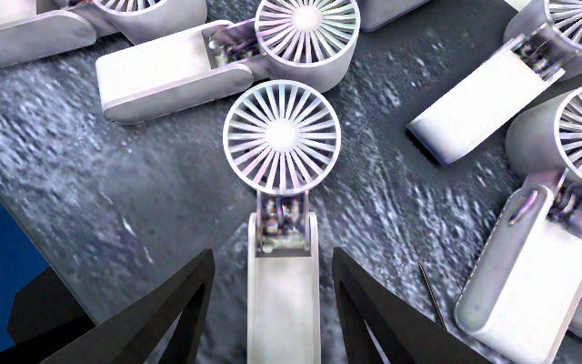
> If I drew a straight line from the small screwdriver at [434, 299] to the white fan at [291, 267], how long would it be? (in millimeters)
Roughly 94 mm.
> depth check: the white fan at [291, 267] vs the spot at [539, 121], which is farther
The spot at [539, 121].
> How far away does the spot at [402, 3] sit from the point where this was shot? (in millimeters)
Roughly 167 mm.
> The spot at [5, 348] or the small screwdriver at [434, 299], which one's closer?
The small screwdriver at [434, 299].
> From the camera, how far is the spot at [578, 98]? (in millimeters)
Roughly 136 mm.
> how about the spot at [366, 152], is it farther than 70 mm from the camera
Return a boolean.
True
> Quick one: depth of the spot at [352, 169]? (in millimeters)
Roughly 160 mm.
